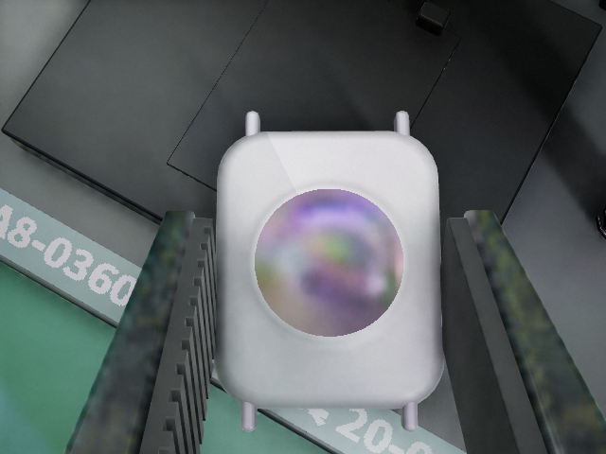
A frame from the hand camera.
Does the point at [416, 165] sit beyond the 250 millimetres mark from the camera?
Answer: Nope
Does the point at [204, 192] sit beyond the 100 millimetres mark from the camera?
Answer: Yep
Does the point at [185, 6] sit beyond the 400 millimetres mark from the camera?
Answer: Nope
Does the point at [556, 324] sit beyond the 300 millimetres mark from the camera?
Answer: Nope
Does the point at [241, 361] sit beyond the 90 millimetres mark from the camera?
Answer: Yep
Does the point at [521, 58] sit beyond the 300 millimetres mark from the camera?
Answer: Nope
